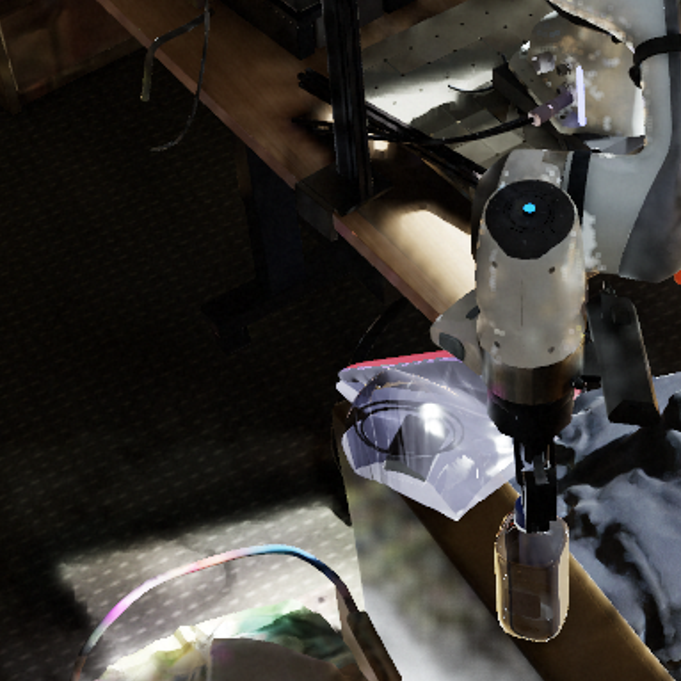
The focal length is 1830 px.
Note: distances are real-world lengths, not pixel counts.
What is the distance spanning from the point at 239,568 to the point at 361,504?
701 millimetres

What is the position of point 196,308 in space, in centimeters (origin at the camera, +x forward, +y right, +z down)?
(315.6, -24.7, -5.4)

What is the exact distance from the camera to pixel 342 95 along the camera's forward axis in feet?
6.830

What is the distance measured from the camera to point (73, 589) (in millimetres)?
2746

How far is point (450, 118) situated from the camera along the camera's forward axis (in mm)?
2264

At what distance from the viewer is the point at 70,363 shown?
10.127 ft

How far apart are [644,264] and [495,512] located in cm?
48.9

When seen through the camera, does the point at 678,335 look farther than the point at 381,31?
Yes

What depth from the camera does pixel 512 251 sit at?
1.396 metres

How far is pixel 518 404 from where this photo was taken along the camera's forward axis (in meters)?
1.517

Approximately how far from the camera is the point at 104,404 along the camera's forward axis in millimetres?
3013

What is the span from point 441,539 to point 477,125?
0.602 m

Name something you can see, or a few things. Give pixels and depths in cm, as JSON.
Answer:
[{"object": "bottle", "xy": [518, 557], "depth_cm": 167.4}]

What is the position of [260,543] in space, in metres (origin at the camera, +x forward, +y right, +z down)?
(2.780, -0.122, 0.309)

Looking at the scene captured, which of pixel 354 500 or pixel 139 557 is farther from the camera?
pixel 139 557

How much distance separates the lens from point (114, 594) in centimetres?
273.3

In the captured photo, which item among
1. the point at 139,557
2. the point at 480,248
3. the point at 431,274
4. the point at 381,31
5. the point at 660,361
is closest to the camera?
the point at 480,248

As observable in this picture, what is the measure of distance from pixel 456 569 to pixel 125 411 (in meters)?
1.242
